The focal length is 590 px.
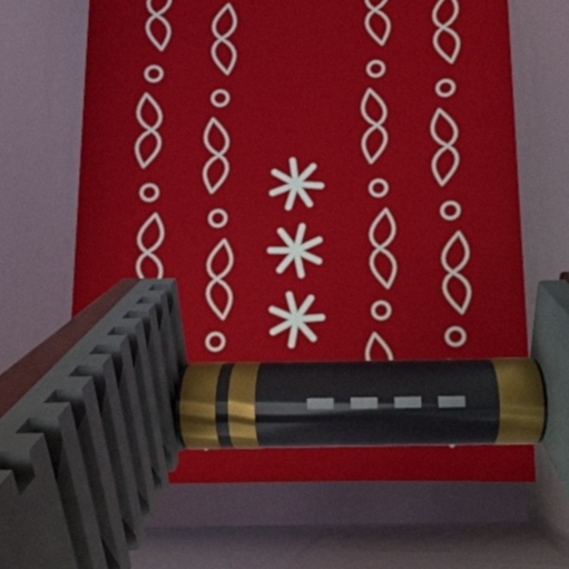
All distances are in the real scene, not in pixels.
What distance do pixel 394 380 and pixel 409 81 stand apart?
0.225m

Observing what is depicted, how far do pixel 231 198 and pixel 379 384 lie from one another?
20.8cm

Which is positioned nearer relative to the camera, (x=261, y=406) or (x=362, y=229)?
(x=261, y=406)

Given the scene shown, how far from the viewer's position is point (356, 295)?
250 millimetres

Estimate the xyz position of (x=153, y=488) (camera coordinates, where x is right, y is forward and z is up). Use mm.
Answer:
(-13, 62, -21)

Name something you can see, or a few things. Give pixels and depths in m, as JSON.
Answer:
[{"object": "battery", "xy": [359, 404], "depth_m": 0.066}]

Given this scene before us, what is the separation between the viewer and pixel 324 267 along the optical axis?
255 millimetres

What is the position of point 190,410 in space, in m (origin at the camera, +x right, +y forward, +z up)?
(-0.010, 0.069, -0.015)

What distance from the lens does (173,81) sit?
0.281m

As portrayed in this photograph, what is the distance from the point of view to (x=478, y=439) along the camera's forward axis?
0.066m

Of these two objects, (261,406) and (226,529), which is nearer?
(261,406)

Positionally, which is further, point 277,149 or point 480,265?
point 277,149

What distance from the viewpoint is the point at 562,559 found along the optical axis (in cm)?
17.2

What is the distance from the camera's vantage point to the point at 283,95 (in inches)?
10.75

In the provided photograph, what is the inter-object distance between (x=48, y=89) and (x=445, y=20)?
0.559ft

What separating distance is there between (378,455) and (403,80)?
0.538ft

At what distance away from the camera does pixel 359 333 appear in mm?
247

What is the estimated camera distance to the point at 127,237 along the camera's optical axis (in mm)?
268
